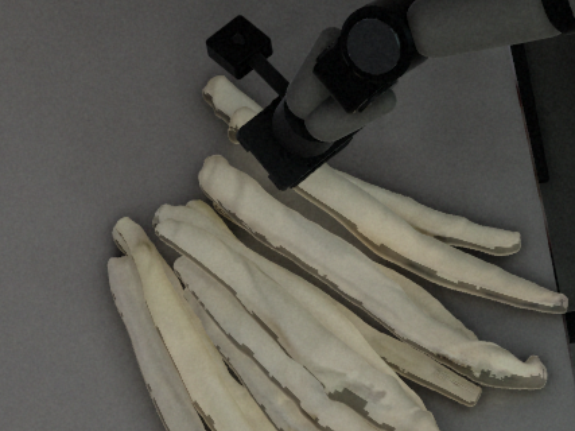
Depth to the point at column 113, row 332, please.
A: 2.56 meters
B: 1.38 meters
C: 0.75 meters
A

Tell me the distance from the viewpoint to the point at column 177, row 72.
A: 1.31 meters
B: 0.64 meters
C: 2.68 meters
C

How far off is the point at column 520, row 233 from whoever took this picture?
A: 5.31 meters
B: 1.28 meters
C: 2.61 meters
C

Check whether the distance from the camera to the point at column 528, row 178 is below 2 meters.
A: No
B: Yes
A

Tell me if the point at column 431, row 286 is beyond 4.6 meters from the camera.
A: Yes
B: No
B

how far away is the point at column 49, row 101 from the point at column 113, row 332
A: 0.24 meters
B: 0.38 meters
A

Using depth, how far is the point at column 528, row 178 from the point at column 520, row 233?
0.06 meters

